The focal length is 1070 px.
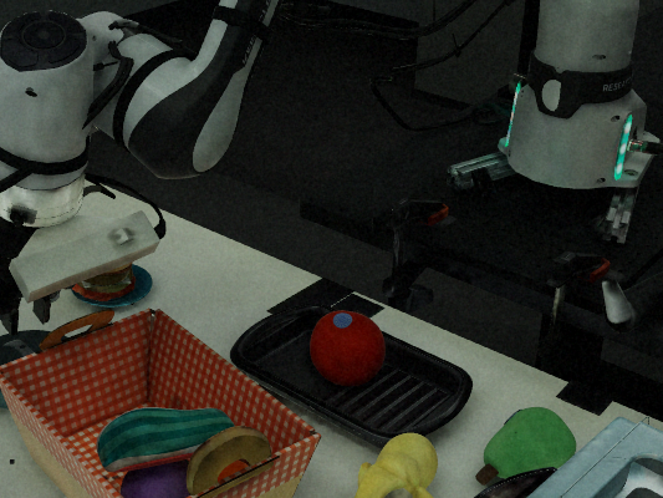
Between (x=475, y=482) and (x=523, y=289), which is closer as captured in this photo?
(x=475, y=482)

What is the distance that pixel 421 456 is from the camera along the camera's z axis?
0.97 meters

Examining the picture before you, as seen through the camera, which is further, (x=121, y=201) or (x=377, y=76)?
(x=121, y=201)

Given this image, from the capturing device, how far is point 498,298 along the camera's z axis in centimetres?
279.5

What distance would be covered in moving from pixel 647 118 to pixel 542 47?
1.419ft

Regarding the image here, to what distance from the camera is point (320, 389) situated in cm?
113.8

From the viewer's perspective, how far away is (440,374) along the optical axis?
1138 millimetres

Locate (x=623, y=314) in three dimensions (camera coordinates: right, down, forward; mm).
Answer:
(299, 67, 1105)

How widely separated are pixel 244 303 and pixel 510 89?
0.46 m

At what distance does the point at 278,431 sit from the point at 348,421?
0.378 ft

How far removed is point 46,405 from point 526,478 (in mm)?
494

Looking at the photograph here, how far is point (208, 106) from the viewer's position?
2.967ft

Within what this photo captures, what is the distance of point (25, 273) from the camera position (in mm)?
912

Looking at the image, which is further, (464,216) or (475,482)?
(464,216)

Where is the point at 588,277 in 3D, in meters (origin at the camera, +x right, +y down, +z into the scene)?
(0.284, 0.031, 1.194)

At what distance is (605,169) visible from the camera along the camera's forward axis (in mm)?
1284

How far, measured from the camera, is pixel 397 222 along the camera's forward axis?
4.112 ft
